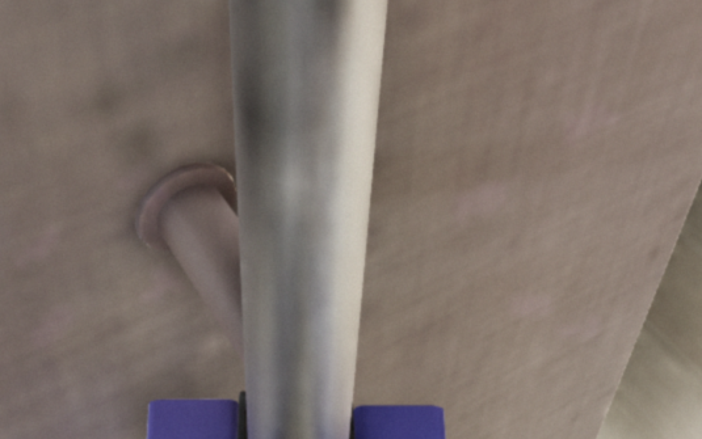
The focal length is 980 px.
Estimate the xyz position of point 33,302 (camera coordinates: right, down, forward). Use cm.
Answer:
(-3.4, 0.9, 10.4)

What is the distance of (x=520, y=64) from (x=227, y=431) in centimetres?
5.8

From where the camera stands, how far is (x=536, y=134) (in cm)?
13.8

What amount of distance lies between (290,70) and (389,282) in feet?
0.27

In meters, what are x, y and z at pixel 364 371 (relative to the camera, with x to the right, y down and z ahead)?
(0.002, 0.024, 0.155)

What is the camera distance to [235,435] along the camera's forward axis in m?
0.11

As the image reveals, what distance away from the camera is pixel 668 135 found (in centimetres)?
16.0

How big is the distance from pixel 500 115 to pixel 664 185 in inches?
2.11

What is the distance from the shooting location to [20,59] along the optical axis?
0.274 ft

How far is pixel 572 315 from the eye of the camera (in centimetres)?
18.5

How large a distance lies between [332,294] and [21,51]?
0.03m

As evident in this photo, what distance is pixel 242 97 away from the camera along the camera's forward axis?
6.5cm

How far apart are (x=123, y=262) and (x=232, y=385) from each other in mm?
35

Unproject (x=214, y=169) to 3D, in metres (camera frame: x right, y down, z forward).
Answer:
(-0.015, -0.005, 0.105)

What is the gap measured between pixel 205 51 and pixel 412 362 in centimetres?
8.2

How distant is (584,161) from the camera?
0.493ft

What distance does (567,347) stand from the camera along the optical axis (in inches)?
7.64

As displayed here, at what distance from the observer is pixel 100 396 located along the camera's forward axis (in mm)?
122
